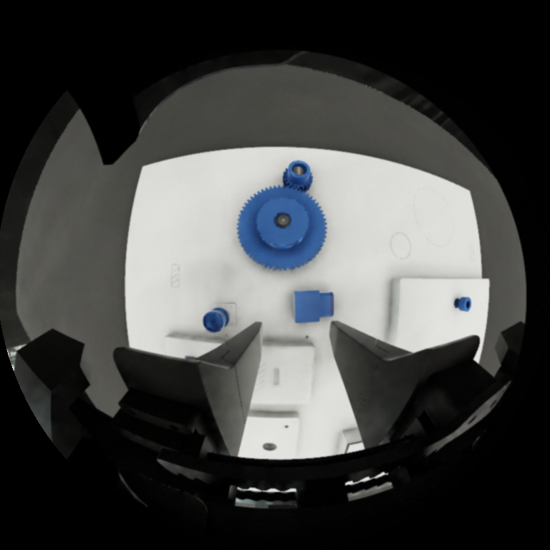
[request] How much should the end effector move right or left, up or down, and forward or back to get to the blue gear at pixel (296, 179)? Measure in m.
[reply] right: 0.001 / up: 0.093 / forward: 0.035
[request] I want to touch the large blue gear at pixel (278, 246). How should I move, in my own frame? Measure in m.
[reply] left: 0.011 / up: 0.046 / forward: 0.023
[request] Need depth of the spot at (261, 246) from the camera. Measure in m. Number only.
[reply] 0.128
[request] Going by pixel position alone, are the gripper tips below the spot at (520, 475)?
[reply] no
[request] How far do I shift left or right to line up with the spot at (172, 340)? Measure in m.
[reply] left: 0.092
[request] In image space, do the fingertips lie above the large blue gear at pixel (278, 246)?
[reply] no
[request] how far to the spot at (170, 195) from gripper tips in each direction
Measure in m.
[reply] left: 0.105 / up: 0.092 / forward: 0.053
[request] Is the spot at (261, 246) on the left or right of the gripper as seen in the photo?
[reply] left
